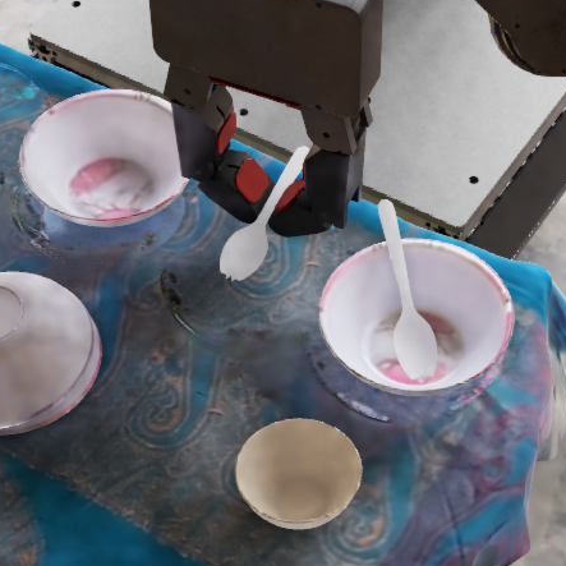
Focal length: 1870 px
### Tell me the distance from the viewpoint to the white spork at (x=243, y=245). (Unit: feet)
5.2 feet.

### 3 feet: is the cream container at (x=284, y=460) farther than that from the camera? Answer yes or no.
Yes.

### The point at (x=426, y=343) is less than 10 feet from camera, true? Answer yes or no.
Yes.

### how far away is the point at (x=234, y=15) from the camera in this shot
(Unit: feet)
4.6 feet.

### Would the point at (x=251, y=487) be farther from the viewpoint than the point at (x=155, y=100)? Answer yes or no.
No.

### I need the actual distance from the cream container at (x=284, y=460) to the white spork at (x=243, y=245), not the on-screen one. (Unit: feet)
0.7 feet.

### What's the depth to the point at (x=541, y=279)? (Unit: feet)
5.2 feet.

